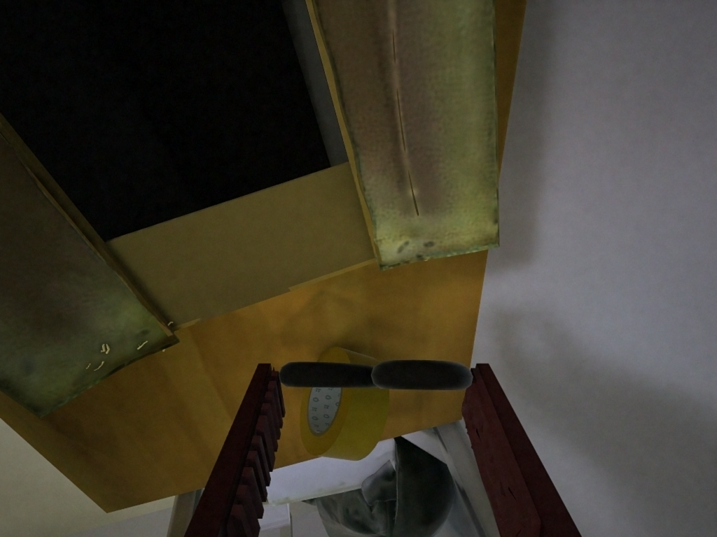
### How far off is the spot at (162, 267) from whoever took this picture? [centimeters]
Close to 17.5 centimetres.

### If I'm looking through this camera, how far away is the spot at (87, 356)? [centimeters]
The spot at (87, 356) sits about 17.4 centimetres away.

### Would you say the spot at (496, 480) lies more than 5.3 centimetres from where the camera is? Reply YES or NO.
YES.

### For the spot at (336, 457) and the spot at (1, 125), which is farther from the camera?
The spot at (336, 457), I'd say.

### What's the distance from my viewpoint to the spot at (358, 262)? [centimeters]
I'd say 20.0 centimetres.

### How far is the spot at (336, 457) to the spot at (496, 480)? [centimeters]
About 33.0 centimetres, straight-line.

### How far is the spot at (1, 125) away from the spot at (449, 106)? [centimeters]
About 18.0 centimetres.

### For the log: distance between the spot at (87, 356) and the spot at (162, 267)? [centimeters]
It's about 6.0 centimetres.

